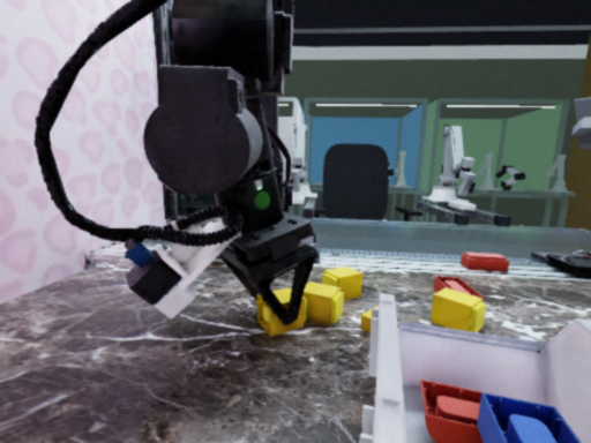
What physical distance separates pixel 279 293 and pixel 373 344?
0.476 ft

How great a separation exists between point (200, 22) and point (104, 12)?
0.55 metres

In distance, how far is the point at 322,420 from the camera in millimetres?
197

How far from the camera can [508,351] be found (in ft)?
0.69

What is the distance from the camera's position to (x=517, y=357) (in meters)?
0.21

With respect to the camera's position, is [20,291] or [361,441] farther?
[20,291]

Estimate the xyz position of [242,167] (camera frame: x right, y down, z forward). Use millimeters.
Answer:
(-30, -31, 173)

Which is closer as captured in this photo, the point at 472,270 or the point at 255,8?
the point at 255,8

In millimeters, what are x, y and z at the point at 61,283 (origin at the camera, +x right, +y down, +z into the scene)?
(-317, 84, 412)

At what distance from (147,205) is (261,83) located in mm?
616

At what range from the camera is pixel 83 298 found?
1.206ft

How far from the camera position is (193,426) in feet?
0.62

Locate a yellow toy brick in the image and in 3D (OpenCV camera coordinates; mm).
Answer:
(331, 302), at (38, 84, 314)

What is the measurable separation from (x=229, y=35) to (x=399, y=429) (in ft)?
0.79

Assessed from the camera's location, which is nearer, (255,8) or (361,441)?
(361,441)

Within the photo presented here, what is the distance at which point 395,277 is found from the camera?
1.545ft

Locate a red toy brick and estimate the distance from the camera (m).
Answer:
[495, 261], 0.512 m

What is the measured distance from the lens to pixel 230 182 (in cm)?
17.6

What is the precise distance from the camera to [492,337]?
210 mm
